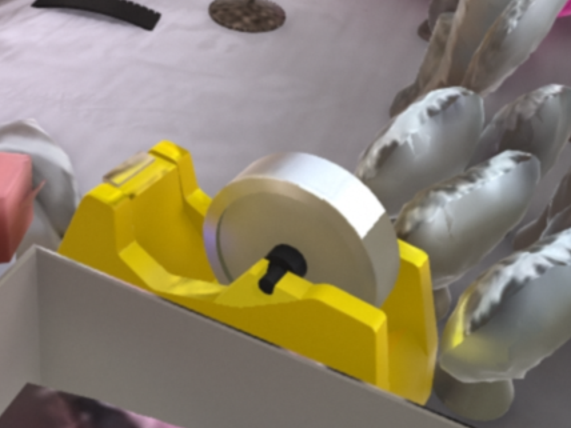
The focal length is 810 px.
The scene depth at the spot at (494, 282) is 0.333 metres.
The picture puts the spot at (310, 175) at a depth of 0.324 metres.
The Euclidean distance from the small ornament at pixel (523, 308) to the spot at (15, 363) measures 0.204 metres.
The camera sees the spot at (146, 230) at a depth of 0.377 metres.
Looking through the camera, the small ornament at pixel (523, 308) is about 0.324 metres away.
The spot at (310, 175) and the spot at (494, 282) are 0.087 metres apart.
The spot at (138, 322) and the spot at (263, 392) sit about 0.054 metres from each other.
